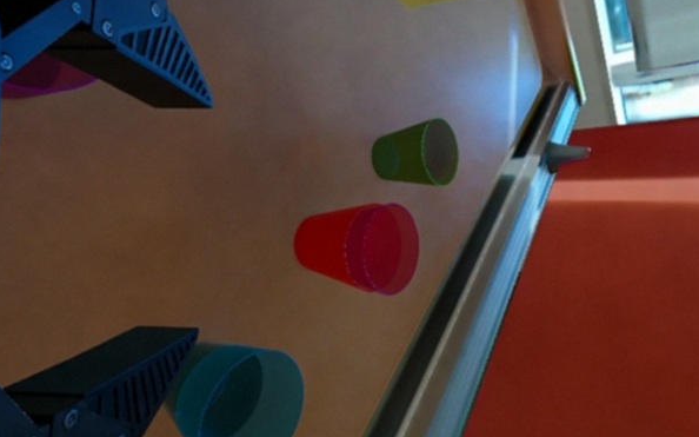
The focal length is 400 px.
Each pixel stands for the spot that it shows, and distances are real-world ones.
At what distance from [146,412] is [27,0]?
131 millimetres

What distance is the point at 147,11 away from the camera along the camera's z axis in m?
0.131

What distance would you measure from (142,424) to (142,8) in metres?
0.139

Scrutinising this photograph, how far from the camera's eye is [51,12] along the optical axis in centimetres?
9.4

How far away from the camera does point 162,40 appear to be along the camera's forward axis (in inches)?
5.62

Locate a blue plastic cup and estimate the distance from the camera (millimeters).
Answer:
(235,435), 313 millimeters

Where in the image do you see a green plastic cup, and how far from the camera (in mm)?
(437, 161), 474 mm

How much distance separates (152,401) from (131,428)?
1.1 cm

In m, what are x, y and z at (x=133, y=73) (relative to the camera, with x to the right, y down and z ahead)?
(-0.074, -0.053, 0.140)

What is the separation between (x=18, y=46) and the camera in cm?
8.7

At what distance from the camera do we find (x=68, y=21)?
10.0cm

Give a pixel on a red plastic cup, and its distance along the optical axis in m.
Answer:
[323,257], 0.354 m

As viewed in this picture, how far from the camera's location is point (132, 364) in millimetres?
143

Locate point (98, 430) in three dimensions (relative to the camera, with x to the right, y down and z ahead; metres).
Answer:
(-0.070, 0.058, 0.127)

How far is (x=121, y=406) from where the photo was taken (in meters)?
0.137

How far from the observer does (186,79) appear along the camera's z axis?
159 millimetres

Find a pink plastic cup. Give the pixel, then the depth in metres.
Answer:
(388, 226), 0.382 metres
